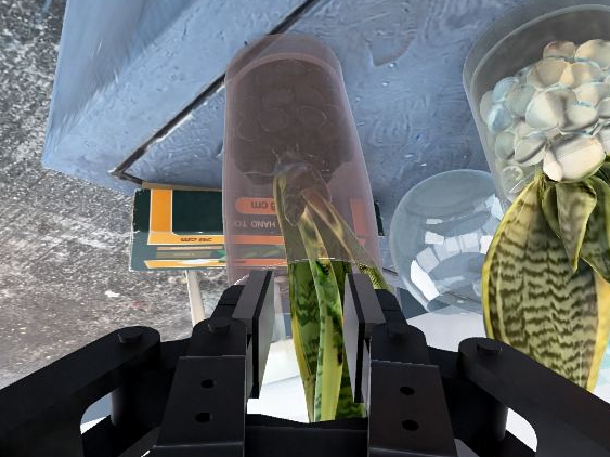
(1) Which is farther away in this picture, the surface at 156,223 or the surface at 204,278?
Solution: the surface at 204,278
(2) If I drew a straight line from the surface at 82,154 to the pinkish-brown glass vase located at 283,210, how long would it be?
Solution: about 28.0 cm
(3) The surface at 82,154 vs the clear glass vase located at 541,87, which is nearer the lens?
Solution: the clear glass vase located at 541,87
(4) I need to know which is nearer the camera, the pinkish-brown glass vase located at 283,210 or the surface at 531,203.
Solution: the pinkish-brown glass vase located at 283,210
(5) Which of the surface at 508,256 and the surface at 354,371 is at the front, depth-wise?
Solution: the surface at 354,371
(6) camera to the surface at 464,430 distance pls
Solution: about 10.8 cm
